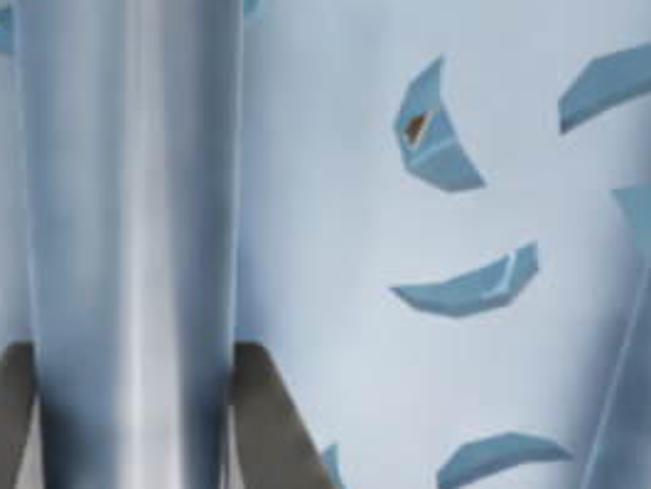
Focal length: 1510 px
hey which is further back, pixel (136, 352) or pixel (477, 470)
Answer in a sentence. Of pixel (136, 352) and pixel (477, 470), the more distant from the viewpoint is pixel (477, 470).
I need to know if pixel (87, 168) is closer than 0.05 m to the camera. No
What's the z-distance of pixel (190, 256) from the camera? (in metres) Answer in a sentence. Pixel (190, 256) is at a depth of 0.109 m.
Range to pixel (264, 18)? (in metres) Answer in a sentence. The distance from the camera to pixel (264, 18) is 0.115 m.
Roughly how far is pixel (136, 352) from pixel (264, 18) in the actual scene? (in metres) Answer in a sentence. The Euclidean distance from pixel (136, 352) to pixel (264, 18) measures 0.027 m.
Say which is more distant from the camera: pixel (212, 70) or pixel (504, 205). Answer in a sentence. For pixel (212, 70) versus pixel (504, 205), the deeper object is pixel (504, 205).
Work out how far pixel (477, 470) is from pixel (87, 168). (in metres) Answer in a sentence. The real-world distance between pixel (477, 470) and pixel (87, 168) is approximately 0.058 m.
